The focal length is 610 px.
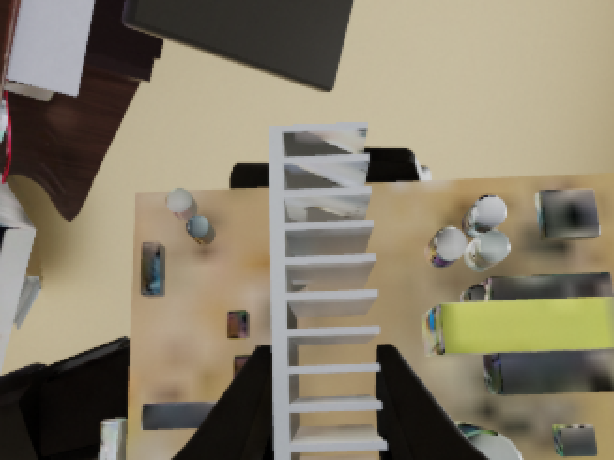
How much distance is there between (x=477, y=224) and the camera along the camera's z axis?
5.23 inches

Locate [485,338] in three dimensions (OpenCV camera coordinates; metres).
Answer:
(0.033, 0.020, 0.114)

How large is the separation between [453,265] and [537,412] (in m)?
0.04

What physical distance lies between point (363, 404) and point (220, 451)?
32mm

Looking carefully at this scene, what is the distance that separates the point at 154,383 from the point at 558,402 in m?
0.09

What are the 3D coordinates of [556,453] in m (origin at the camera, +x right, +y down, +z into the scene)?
(0.053, 0.048, 0.131)

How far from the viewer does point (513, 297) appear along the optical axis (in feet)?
0.42

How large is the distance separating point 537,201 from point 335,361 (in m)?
0.06

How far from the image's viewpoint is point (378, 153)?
133mm

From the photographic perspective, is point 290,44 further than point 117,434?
Yes

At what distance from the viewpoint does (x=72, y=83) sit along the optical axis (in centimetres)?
66.8

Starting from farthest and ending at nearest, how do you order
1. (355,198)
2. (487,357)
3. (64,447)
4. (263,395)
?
(64,447) > (487,357) > (355,198) > (263,395)

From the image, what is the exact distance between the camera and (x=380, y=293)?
0.14 metres

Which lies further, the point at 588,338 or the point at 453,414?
the point at 453,414

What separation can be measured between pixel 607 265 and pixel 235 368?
3.45 inches

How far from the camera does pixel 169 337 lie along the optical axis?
14.0 cm

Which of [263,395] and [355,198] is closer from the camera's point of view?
[263,395]

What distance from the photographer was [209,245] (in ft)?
0.47

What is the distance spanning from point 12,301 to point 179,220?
0.55 m

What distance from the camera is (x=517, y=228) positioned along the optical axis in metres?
0.14

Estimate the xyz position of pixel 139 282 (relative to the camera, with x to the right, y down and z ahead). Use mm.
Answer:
(-39, 12, 143)

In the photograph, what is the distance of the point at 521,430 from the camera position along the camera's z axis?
0.437ft

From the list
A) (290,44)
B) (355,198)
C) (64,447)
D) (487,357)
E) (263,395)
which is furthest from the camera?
(290,44)
